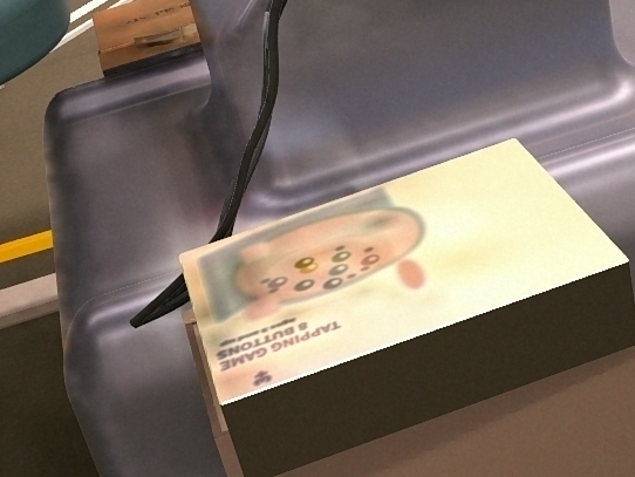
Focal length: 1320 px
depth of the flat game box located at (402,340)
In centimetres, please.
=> 75.2
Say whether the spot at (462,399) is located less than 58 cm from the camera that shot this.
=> no
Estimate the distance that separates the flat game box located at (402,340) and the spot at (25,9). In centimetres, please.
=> 33.4
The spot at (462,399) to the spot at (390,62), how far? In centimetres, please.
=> 38.2
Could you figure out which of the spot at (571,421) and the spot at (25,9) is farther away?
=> spot at (571,421)
